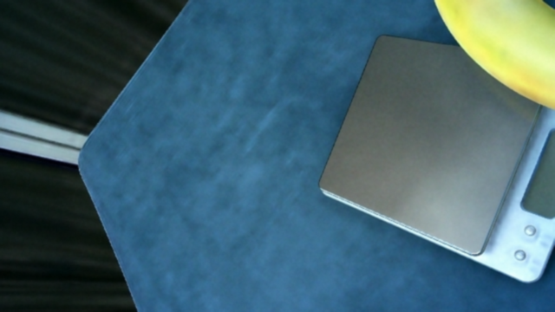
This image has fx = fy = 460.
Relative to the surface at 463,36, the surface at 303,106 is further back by 10.0 centimeters.
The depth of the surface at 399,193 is 24.3 centimeters.
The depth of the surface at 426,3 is 27.8 centimeters.
